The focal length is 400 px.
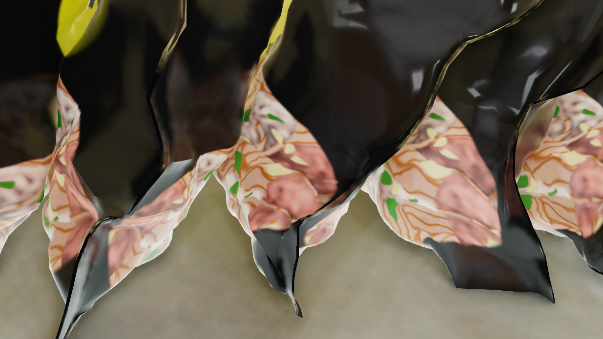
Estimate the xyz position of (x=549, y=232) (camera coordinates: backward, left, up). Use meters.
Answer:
(-0.151, -0.094, -0.024)

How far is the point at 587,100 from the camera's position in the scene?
13.2 centimetres

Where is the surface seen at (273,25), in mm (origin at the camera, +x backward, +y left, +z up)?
(-104, 7, 38)

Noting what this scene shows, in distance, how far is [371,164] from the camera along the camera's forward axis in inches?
3.74

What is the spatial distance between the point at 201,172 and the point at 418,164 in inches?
2.61

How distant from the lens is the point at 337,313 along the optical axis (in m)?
0.109

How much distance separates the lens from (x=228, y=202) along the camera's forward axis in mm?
132

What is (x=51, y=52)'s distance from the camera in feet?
0.329

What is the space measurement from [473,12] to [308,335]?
9.0 cm

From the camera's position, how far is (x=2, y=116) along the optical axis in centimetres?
9.4

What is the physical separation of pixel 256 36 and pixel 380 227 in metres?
0.092

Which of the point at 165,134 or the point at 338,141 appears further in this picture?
the point at 338,141

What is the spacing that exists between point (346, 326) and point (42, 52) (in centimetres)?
10.3

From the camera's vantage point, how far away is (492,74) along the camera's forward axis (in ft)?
0.375

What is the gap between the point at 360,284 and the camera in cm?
12.2

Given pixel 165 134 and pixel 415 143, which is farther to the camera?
pixel 415 143

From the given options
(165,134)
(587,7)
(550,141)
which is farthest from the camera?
(550,141)
